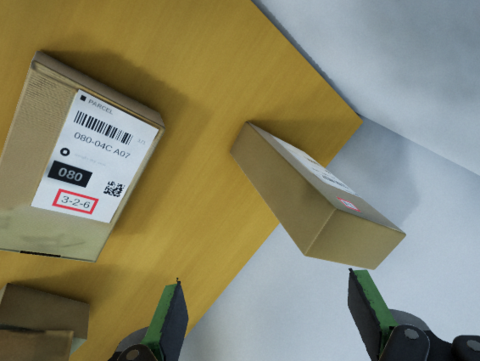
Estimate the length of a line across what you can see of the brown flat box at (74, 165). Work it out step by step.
Physical span ~ 20.3 cm
Edge pixels: (45, 256), (102, 83)
Apparent span = sqrt((102 - 45)**2 + (256 - 83)**2) = 182 px
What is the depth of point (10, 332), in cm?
33.9
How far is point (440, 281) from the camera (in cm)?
32.0
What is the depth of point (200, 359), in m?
0.565
